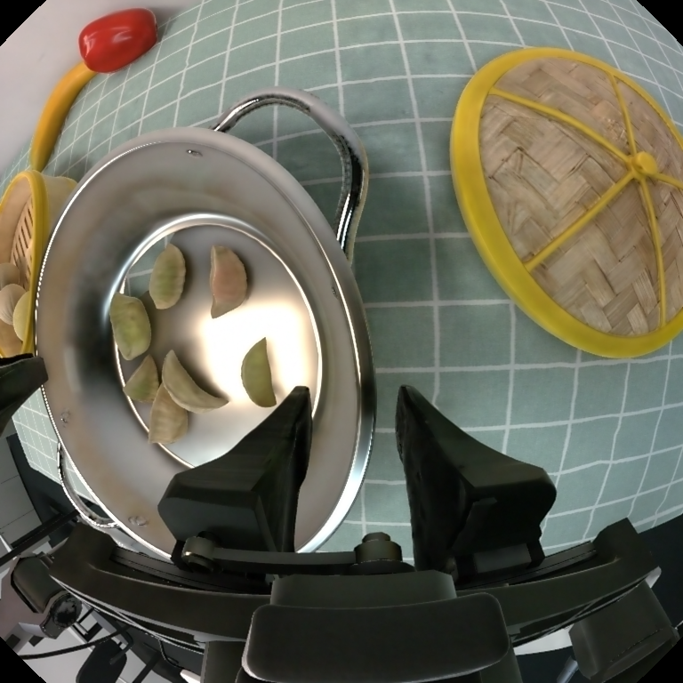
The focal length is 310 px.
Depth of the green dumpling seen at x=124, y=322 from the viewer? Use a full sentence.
The camera sees the green dumpling seen at x=124, y=322 at a depth of 19.6 cm.
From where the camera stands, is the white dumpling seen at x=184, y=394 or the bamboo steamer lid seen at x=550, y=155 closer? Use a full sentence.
Comparing the white dumpling seen at x=184, y=394 and the bamboo steamer lid seen at x=550, y=155, the smaller distance from the camera belongs to the bamboo steamer lid.
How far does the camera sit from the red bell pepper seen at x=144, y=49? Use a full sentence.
Along the camera's viewing axis, the red bell pepper seen at x=144, y=49 is 17.8 cm out.
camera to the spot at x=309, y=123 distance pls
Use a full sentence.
The distance between the camera and the spot at x=309, y=123 comes out to 17.0 cm.
